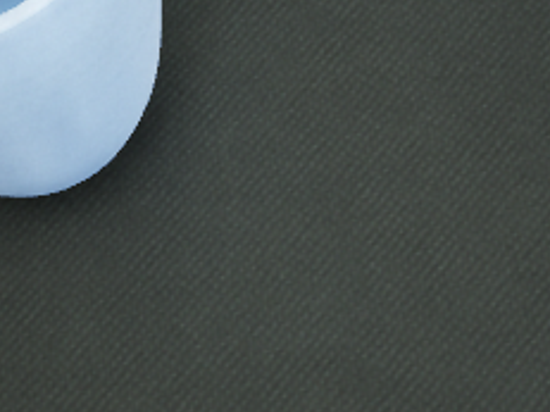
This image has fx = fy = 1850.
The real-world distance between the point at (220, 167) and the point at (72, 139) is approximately 0.052m.
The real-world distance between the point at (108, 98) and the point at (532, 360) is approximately 0.103m.
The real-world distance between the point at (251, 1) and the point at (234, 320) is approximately 0.074m.
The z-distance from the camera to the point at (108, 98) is 0.347m.
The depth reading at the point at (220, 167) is 0.397m.
